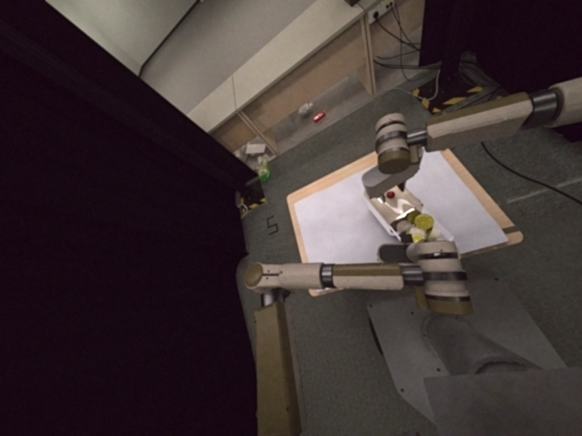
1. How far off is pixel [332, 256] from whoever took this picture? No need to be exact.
87 cm
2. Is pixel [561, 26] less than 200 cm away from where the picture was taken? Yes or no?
yes
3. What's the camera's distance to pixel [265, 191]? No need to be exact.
212 cm
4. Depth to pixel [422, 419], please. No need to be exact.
100 cm
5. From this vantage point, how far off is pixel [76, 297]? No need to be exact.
87 cm
